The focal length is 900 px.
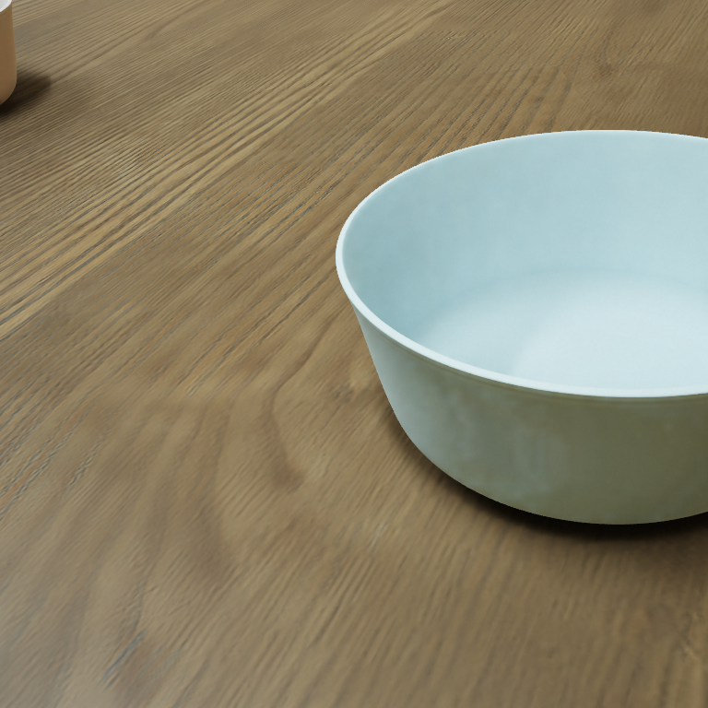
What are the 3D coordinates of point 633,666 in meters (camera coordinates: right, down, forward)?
(0.051, 0.057, 0.165)

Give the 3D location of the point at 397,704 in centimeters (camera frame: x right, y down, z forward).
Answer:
(0.8, 6.3, 16.4)

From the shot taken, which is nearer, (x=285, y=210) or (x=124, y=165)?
(x=285, y=210)

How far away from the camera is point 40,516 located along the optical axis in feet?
0.699

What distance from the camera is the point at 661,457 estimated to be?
0.166 meters

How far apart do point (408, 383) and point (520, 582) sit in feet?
0.152

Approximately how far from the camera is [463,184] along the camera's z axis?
0.246 m

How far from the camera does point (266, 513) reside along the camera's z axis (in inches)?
8.15

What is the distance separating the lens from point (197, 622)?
18.3 centimetres

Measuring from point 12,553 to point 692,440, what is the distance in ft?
0.482

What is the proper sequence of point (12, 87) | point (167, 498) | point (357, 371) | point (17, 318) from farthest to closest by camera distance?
point (12, 87), point (17, 318), point (357, 371), point (167, 498)

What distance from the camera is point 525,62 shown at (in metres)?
0.449

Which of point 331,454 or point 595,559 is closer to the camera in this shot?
point 595,559

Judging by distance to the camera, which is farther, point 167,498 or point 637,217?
point 637,217

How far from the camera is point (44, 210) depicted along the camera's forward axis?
357mm

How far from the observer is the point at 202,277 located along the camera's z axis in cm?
30.1

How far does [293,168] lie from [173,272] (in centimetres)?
8.7

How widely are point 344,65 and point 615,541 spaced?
34.5 cm

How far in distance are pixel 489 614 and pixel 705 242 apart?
0.123m

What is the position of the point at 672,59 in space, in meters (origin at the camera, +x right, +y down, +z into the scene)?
(0.152, -0.141, 0.432)

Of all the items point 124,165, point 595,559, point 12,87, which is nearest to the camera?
point 595,559

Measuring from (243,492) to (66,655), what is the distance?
0.053m

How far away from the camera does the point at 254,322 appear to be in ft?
0.901
